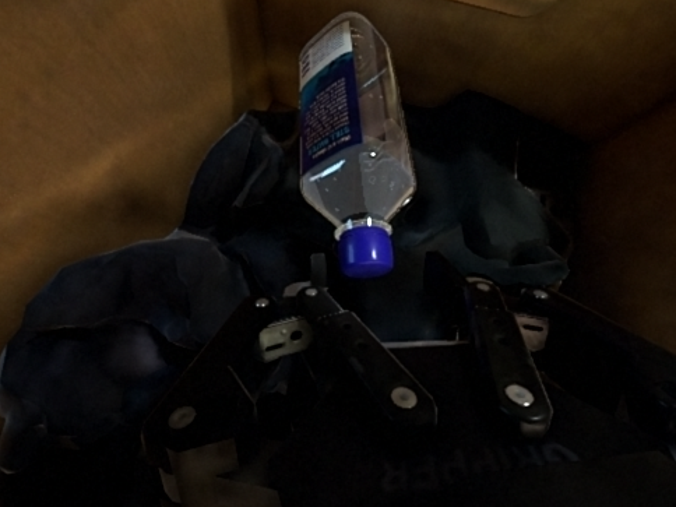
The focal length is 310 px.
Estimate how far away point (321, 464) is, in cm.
6.2
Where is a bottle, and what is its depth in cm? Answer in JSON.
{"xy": [368, 172], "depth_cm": 16.6}
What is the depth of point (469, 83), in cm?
25.3
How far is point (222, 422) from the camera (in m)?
0.068
